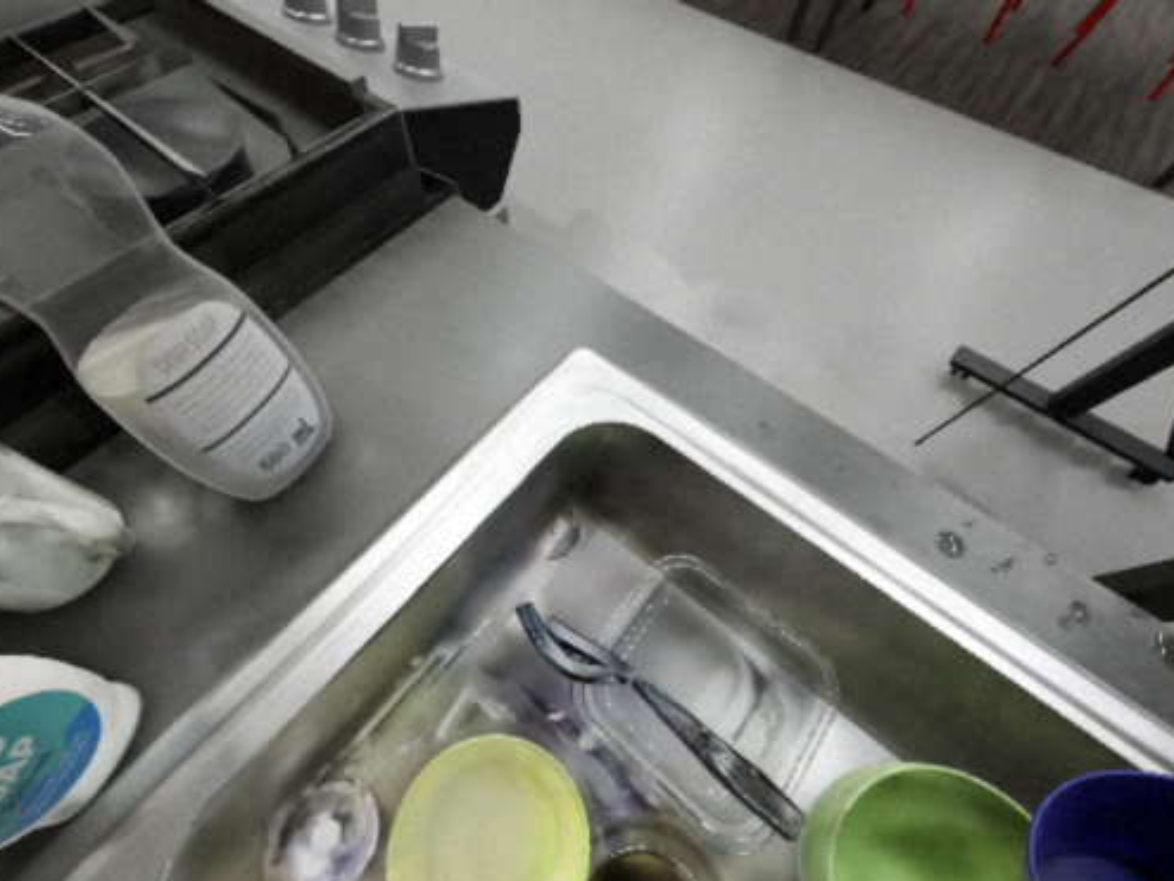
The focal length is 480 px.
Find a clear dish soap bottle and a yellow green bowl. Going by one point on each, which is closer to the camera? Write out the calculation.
Clear dish soap bottle: at (181, 331), depth ≈ 20.0 cm
Yellow green bowl: at (521, 825), depth ≈ 33.7 cm
Depths: 20.0 < 33.7
Closer to the camera: clear dish soap bottle
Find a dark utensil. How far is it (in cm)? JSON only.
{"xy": [764, 808], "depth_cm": 28.7}
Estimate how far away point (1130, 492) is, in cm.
127.8
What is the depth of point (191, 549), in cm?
29.2
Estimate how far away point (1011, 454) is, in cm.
132.0
